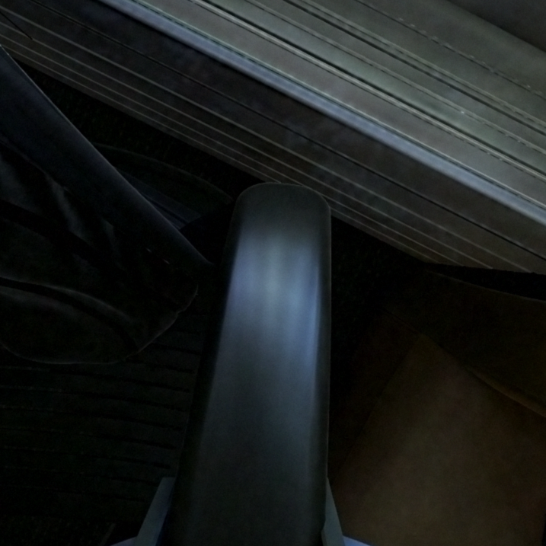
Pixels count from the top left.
**Question:** I'd like the distance from the camera to the black office chair at pixel 257,333.
**Answer:** 12.8cm

**Question:** camera to point 160,530 longer than camera to point 444,263? (Y/N)
**Answer:** N

**Question:** What's the camera's distance to point 470,182?
**Answer:** 27.2cm

**Question:** What's the depth to point 373,410?
**Answer:** 59.1cm

**Question:** how far point 355,151 from the black office chair at pixel 257,333
**Answer:** 24.7cm

**Question:** Give the 3D distance separating point 160,530 and point 461,36.
**Answer:** 37.4cm

**Question:** camera to point 416,343 distance pls
**Answer:** 56.9cm

**Question:** distance from point 416,343 to point 373,410?
**Answer:** 14.0cm

